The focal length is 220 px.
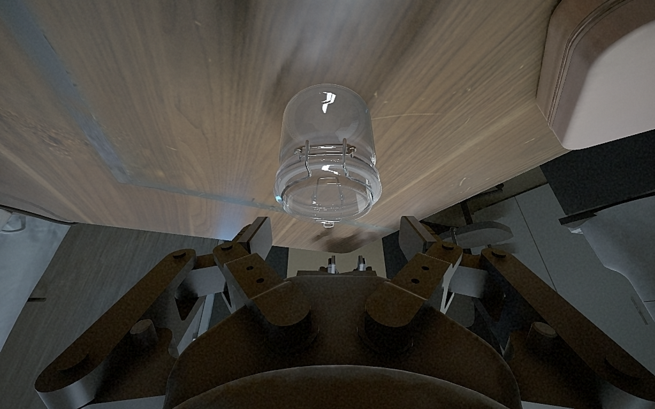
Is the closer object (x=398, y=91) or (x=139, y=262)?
(x=398, y=91)

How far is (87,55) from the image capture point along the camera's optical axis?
153 millimetres

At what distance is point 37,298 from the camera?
3.594ft

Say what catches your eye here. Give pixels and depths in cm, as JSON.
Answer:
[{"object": "clear container", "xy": [333, 156], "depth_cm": 13.6}]

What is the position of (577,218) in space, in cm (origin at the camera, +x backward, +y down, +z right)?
(-40.3, 2.6, 45.3)

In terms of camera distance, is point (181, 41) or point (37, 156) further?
point (37, 156)

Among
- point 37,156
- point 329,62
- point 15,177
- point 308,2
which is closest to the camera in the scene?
point 308,2

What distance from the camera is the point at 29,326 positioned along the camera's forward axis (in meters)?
1.091

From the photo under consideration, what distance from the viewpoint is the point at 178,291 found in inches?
3.81

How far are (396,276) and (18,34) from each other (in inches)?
10.46

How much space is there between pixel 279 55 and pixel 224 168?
0.525 feet

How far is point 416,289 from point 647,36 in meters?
0.158

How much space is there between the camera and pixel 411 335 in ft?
0.186

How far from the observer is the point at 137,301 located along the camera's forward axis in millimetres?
71

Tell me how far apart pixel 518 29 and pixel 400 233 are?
5.90 inches

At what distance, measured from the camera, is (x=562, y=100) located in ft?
0.483

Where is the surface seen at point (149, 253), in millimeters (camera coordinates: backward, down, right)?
(-1416, 312, -1136)

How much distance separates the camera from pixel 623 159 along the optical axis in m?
0.360
